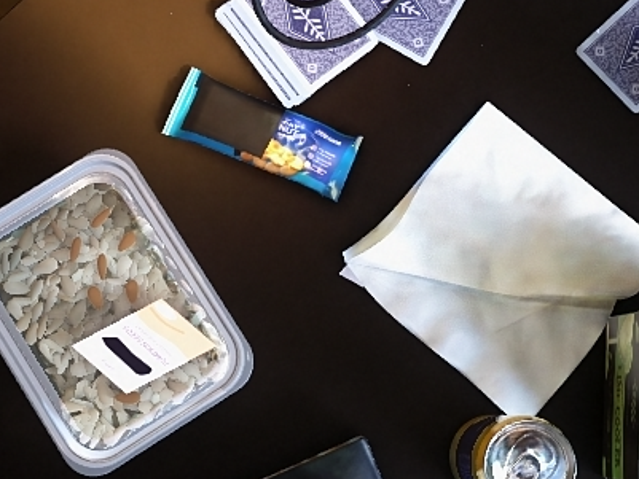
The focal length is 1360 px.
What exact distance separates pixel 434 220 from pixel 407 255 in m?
0.032

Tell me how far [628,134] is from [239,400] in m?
0.332

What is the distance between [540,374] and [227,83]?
0.299 metres

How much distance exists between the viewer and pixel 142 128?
95.5 cm

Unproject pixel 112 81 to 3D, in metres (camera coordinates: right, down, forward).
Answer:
(-0.147, -0.112, 0.959)

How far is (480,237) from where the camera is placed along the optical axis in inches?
37.19

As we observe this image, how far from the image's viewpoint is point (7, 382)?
930 mm

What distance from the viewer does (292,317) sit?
942 millimetres

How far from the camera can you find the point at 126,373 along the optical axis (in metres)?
0.868

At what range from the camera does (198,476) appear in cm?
92.7

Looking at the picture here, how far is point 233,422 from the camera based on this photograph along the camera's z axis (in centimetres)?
93.2

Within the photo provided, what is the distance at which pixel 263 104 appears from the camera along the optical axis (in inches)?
37.38

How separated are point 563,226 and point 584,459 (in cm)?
16.0

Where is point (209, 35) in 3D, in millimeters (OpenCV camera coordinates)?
(-78, -146, 965)
